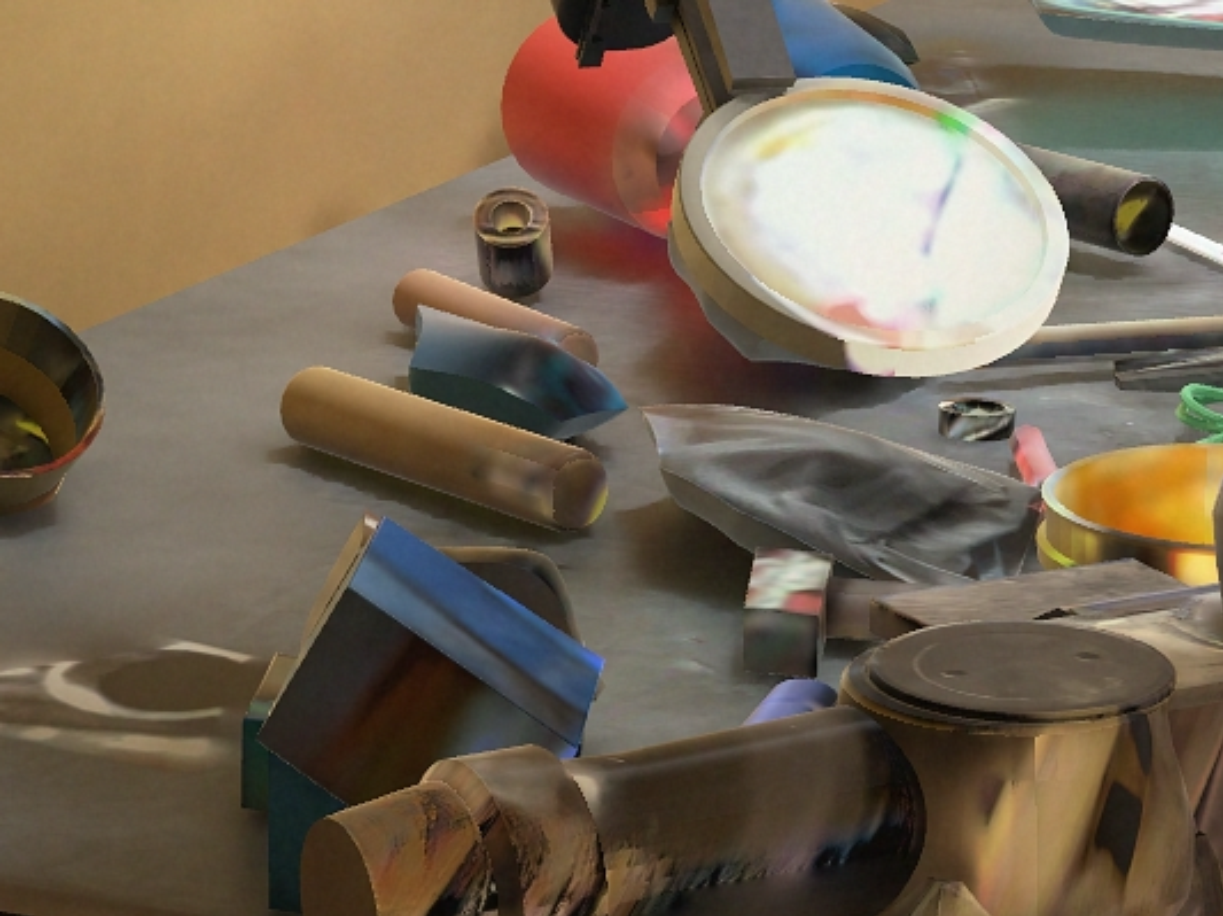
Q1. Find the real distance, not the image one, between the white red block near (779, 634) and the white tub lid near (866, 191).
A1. 0.20 metres

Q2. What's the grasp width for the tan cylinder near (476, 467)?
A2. 0.03 metres

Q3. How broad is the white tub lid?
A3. 0.11 metres

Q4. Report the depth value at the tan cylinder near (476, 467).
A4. 1.73 metres

